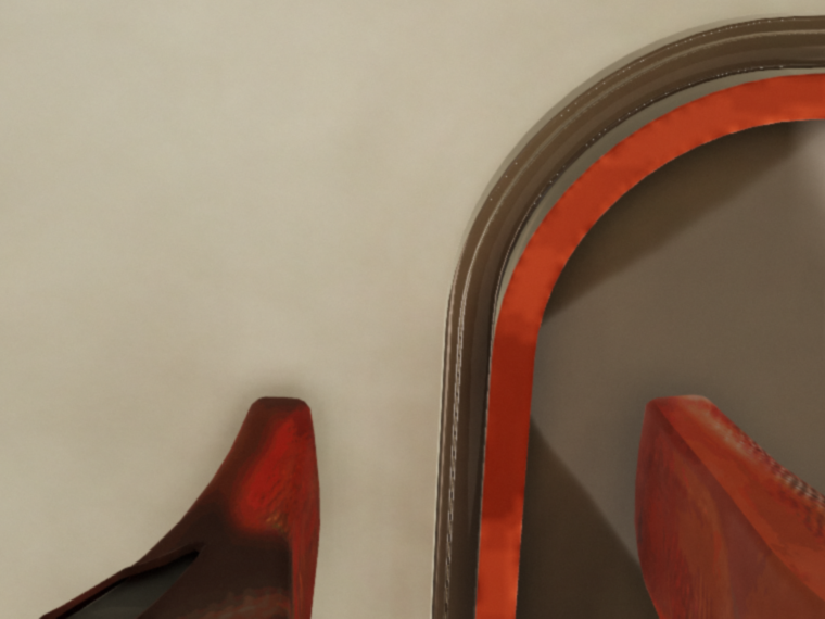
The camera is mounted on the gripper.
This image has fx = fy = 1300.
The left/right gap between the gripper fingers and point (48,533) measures six centimetres left.
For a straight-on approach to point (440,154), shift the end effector zero centimetres left and four centimetres up.
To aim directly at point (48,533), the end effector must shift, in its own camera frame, down.
